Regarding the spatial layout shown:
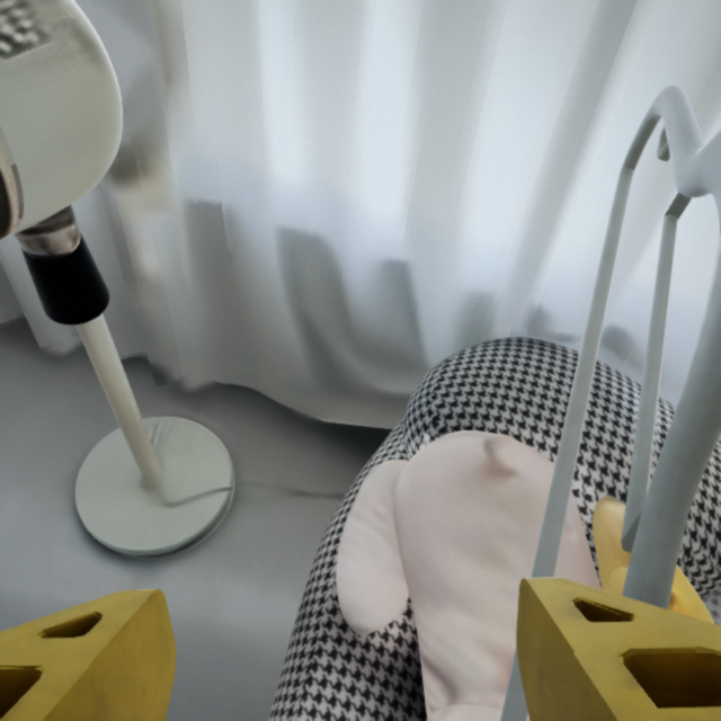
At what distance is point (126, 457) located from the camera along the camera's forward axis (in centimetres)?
149.0

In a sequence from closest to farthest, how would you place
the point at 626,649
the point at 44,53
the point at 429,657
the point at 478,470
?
the point at 626,649, the point at 44,53, the point at 429,657, the point at 478,470

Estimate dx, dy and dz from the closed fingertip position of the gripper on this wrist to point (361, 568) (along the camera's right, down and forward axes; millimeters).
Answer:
(3, 210, 737)

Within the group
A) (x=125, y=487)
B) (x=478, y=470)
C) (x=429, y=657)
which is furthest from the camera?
(x=125, y=487)

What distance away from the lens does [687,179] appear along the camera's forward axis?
0.191 meters

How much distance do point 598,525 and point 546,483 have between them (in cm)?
7.2

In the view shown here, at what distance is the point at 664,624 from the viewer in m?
0.075

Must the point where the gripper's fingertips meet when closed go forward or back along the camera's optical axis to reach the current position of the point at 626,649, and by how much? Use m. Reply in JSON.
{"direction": "back", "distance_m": 0.025}

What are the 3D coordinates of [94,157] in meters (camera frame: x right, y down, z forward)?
(-0.267, -0.204, 0.709)

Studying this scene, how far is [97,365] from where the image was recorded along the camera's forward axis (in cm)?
107.6

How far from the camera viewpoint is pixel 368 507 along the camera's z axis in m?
0.861

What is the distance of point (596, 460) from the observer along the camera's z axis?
848mm

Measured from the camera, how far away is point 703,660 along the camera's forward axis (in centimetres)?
7.0

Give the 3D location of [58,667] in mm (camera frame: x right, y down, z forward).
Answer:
(-31, 31, 71)

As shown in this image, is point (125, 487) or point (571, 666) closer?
point (571, 666)

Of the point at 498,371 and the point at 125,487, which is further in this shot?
the point at 125,487

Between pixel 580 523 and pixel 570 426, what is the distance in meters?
0.621

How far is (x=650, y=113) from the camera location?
319mm

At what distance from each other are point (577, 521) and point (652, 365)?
69.3 centimetres

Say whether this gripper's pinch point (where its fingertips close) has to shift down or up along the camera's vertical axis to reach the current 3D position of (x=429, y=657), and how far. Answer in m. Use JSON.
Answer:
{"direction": "down", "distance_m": 0.277}

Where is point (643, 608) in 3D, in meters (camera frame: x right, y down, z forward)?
(0.032, 0.028, 0.079)

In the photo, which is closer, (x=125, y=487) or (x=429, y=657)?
(x=429, y=657)

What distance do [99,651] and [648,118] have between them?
1.069 feet

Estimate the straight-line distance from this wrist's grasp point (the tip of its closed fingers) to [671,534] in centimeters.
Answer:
6.1

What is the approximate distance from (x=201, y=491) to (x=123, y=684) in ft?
4.692

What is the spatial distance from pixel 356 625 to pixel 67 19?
69.9 cm

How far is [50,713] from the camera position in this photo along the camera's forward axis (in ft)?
0.209
